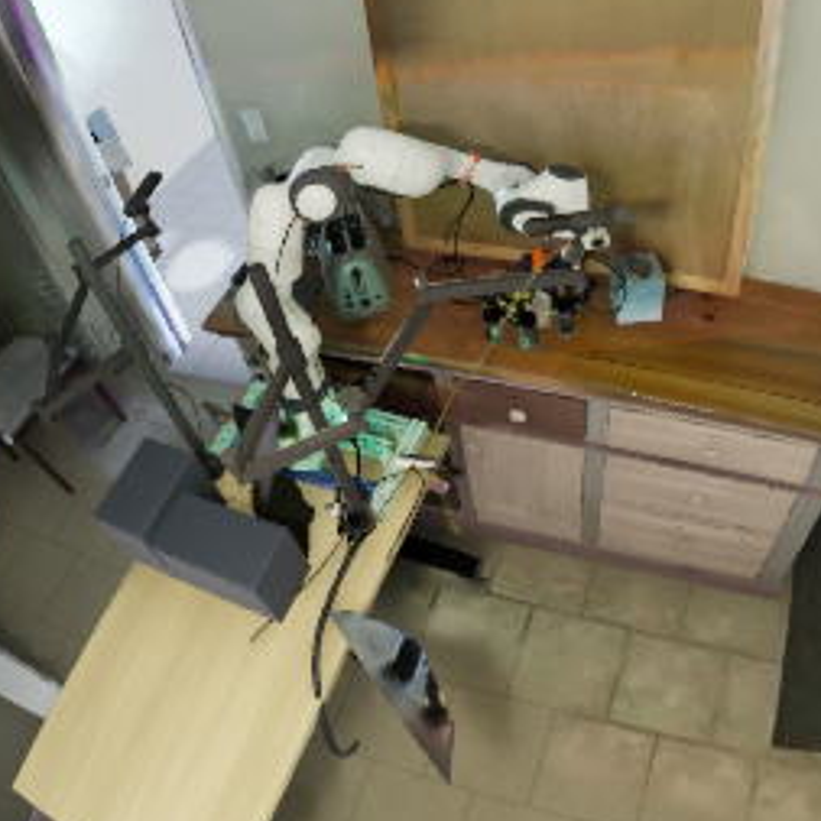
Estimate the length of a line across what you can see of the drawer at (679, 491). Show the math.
Actual size: about 51.5 cm
Opposite edges: (603, 475), (788, 514)
Size in pixels = sqrt((788 - 603)^2 + (514 - 475)^2) = 189 px
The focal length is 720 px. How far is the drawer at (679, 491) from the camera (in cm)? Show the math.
Depth = focal length * actual size / size in pixels = 720 * 51.5 / 189 = 196.2 cm
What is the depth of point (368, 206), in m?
2.013
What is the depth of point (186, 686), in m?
1.417
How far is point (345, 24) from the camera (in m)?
1.515
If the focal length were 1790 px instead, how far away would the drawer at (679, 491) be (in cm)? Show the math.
Depth = focal length * actual size / size in pixels = 1790 * 51.5 / 189 = 487.8 cm
